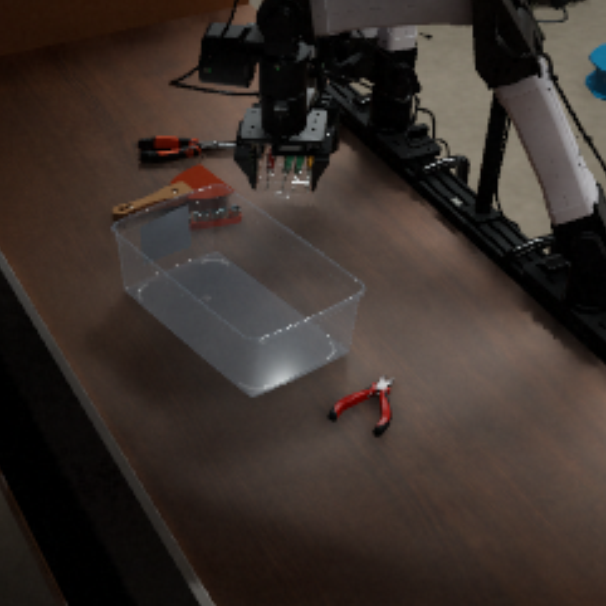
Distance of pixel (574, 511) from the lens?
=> 151 cm
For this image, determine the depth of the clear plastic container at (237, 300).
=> 181 cm
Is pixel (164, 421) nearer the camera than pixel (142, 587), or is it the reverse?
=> pixel (142, 587)
